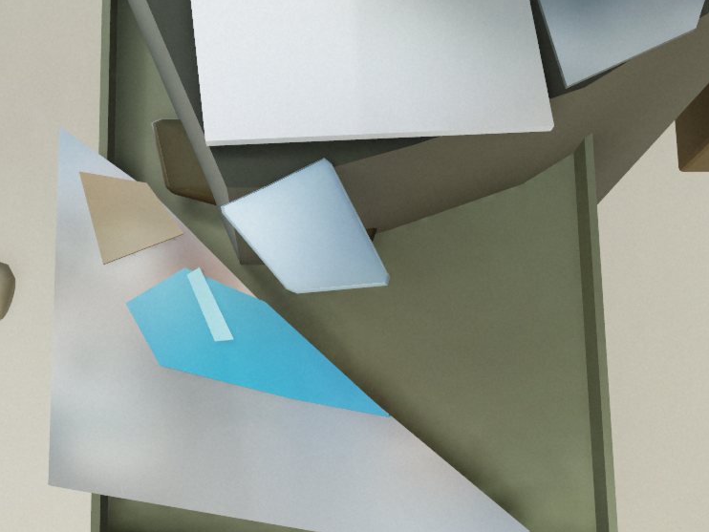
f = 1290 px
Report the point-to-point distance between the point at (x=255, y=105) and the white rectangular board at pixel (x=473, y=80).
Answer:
0.103 m
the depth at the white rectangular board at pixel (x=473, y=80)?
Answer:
0.605 m
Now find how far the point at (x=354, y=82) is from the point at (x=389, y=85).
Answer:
0.017 m
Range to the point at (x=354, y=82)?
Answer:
0.602 m
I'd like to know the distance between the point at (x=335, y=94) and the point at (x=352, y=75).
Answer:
0.012 m
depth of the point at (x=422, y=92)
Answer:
0.603 m
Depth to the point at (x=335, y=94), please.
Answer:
0.600 m
